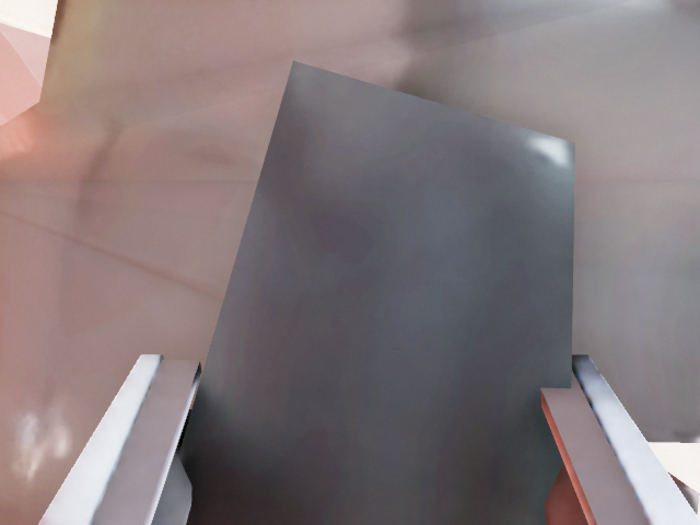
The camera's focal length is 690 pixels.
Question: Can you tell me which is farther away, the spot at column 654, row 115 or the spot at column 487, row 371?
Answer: the spot at column 654, row 115

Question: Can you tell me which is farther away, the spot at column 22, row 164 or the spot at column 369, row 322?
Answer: the spot at column 22, row 164

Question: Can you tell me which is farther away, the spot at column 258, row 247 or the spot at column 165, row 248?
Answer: the spot at column 165, row 248

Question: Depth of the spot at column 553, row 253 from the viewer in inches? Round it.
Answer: 5 in

